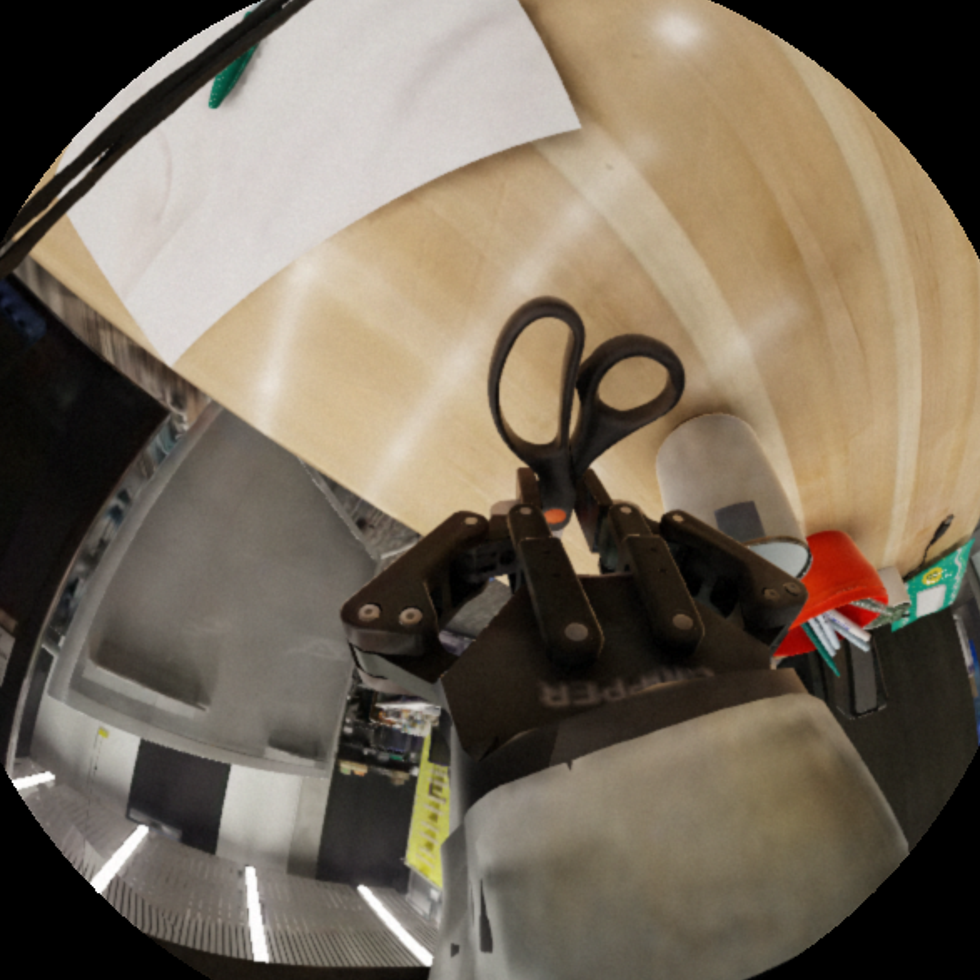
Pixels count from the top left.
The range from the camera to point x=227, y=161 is 10 centimeters.
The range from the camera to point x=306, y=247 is 14 centimeters.
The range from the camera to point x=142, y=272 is 14 centimeters.
